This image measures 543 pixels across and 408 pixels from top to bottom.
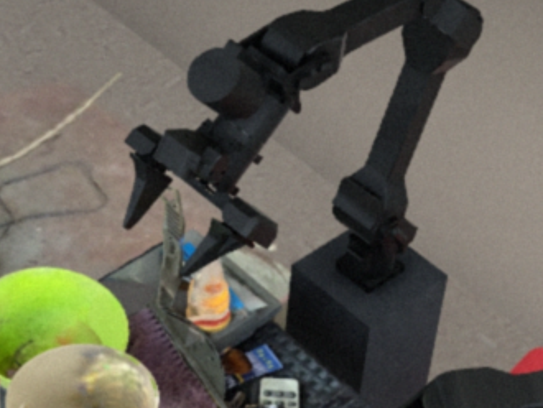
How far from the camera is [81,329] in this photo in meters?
1.87

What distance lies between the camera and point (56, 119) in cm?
329.9

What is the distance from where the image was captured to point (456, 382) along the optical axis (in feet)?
4.74

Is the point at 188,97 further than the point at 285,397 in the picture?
Yes

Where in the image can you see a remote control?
[288,392]

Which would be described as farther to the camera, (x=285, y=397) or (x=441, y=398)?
(x=285, y=397)

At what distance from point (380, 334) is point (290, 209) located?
1125mm

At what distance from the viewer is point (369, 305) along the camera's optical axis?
204.2 cm

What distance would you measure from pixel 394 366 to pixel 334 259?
16.1 cm

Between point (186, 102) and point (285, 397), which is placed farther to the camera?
point (186, 102)

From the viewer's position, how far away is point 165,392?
1.83 m

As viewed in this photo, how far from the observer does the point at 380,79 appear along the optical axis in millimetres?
3460

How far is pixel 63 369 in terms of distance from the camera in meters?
1.61

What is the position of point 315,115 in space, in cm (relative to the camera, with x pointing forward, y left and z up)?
(336.2, -8.8, 17.8)

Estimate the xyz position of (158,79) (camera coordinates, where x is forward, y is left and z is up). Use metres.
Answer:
(3.408, 0.232, 0.256)

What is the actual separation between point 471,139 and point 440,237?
0.981 feet

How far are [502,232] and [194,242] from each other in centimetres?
124.1

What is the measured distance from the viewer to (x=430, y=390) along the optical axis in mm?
1456
